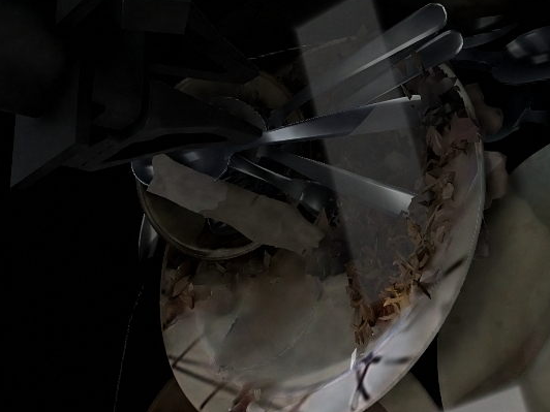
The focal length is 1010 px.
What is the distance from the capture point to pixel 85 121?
15.35 inches

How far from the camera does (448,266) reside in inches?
17.43

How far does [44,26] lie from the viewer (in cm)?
39.5

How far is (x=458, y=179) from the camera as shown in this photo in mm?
457

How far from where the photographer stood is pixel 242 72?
18.84 inches

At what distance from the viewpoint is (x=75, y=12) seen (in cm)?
37.2

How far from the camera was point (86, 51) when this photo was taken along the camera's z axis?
39.8 cm

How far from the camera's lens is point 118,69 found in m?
0.406

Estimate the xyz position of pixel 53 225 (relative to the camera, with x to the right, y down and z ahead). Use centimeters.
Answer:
(-13.2, 1.2, 61.1)

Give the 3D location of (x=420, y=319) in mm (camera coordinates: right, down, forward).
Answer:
(64, 50, 444)

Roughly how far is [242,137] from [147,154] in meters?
0.044

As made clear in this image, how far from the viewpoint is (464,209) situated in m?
0.447

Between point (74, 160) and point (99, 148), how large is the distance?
0.067 ft

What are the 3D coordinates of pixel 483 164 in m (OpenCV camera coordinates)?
(0.093, -0.018, 0.449)
